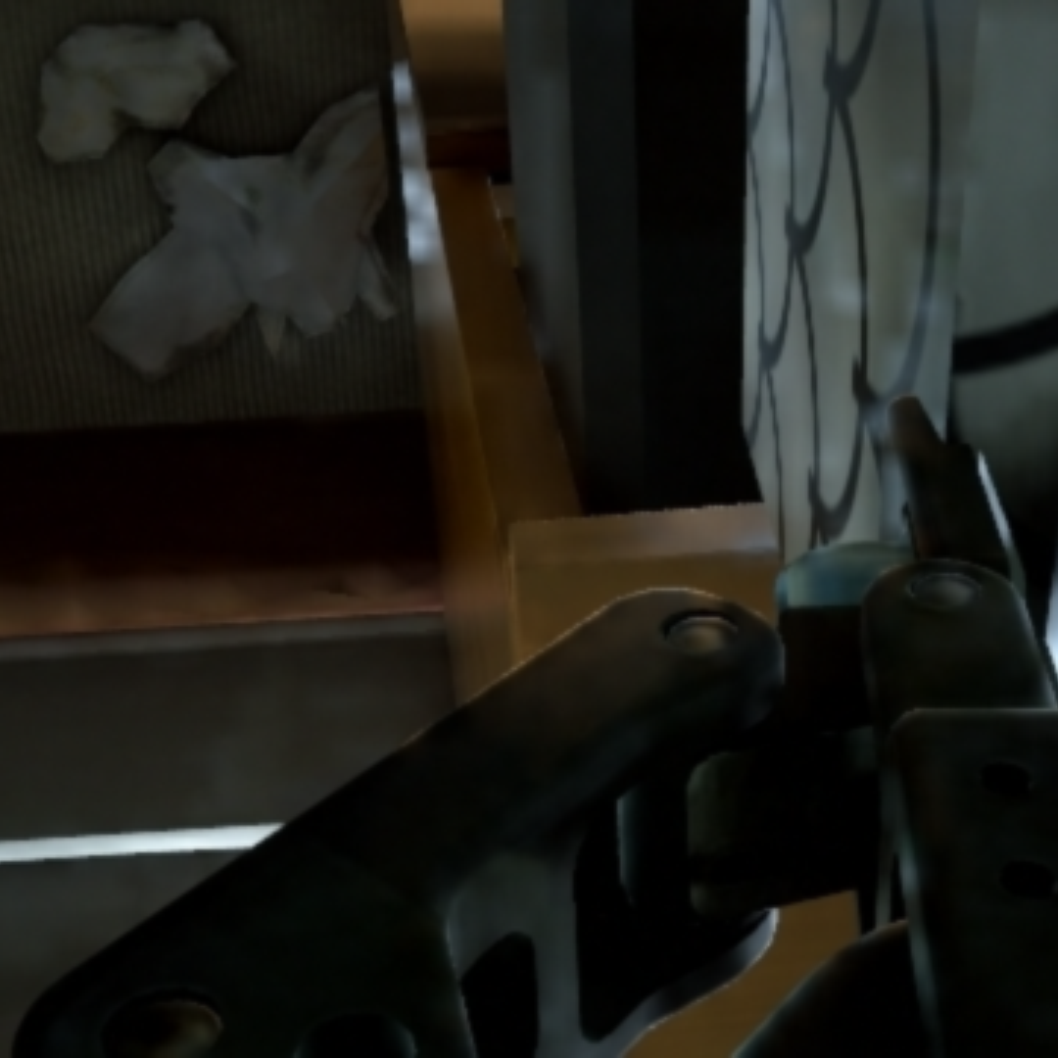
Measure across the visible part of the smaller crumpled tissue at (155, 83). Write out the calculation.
Real size ≈ 10.3 cm
Endpoints: (41, 98), (225, 74)
Size in pixels = √((225 − 41)² + (98 − 74)²) = 186 px
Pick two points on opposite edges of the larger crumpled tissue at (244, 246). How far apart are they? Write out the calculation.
Real size ≈ 12.5 cm
Endpoints: (219, 153), (276, 360)
Size in pixels = √((276 − 219)² + (360 − 153)²) = 215 px
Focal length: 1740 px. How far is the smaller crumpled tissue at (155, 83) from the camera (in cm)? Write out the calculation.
Depth = focal length × real size / size in pixels = 1740 × 10.3 / 186 = 96.4 cm
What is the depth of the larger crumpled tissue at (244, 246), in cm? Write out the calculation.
Depth = focal length × real size / size in pixels = 1740 × 12.5 / 215 = 101.2 cm
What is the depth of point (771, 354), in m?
0.26
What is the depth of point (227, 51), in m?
1.01
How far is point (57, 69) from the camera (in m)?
0.99
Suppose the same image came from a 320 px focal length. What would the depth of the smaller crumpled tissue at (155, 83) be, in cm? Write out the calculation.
Depth = focal length × real size / size in pixels = 320 × 10.3 / 186 = 17.7 cm
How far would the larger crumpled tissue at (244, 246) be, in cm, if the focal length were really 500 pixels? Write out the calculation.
Depth = focal length × real size / size in pixels = 500 × 12.5 / 215 = 29.1 cm
